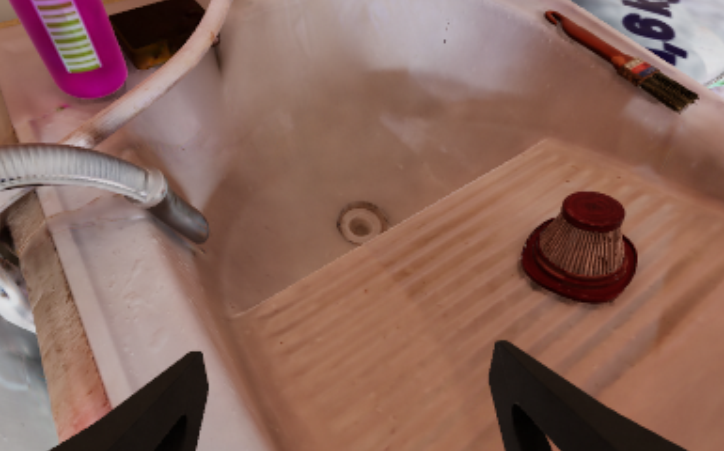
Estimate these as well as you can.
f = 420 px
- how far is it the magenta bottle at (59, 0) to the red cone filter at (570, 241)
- approx. 17.9 inches
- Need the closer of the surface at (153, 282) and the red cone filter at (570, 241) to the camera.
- the surface at (153, 282)
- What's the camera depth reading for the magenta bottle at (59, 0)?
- approx. 11.8 inches
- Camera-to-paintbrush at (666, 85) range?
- approx. 18.6 inches
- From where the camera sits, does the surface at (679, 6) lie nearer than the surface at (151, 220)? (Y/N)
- N
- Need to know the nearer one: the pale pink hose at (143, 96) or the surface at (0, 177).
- the surface at (0, 177)
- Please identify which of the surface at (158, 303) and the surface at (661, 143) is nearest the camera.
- the surface at (158, 303)
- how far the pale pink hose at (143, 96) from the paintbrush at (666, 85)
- approx. 21.1 inches
